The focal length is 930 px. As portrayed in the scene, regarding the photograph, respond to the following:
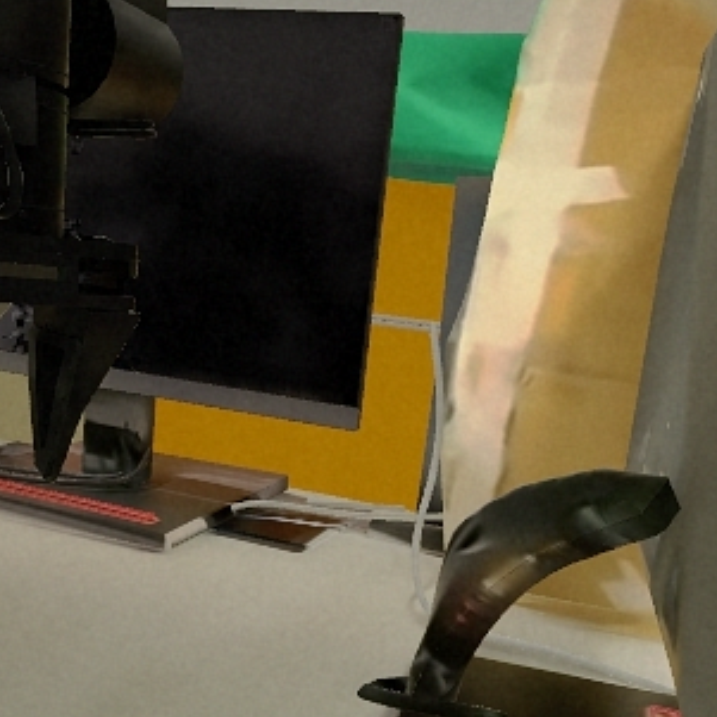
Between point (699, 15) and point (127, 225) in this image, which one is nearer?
point (699, 15)

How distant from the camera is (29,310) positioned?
77.4 cm

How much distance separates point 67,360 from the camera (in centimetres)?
36.7

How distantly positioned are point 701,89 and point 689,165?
0.058 m

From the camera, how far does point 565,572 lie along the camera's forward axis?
0.666 metres

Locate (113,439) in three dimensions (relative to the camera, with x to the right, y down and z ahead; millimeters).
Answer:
(-215, 72, 810)

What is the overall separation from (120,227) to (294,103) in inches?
6.75

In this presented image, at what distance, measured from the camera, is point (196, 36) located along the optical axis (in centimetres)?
70.2

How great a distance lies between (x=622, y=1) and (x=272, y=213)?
287 millimetres

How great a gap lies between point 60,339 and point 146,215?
1.217 ft

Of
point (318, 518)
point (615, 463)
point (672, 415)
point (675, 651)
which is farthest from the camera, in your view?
point (318, 518)

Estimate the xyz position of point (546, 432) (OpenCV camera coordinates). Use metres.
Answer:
(0.136, 0.054, 0.669)

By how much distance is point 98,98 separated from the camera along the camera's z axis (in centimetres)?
39.9

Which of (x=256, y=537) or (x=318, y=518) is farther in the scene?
(x=318, y=518)

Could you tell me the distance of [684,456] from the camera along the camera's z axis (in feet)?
1.346

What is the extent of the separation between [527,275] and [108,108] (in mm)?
351

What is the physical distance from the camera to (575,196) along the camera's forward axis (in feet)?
2.198

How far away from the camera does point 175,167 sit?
717 mm

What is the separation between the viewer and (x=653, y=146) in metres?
0.665

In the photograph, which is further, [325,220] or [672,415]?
[325,220]

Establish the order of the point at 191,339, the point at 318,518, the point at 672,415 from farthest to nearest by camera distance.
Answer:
the point at 318,518, the point at 191,339, the point at 672,415

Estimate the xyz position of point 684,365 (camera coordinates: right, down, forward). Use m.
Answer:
(0.158, 0.004, 0.451)

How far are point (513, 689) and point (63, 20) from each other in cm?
40.0
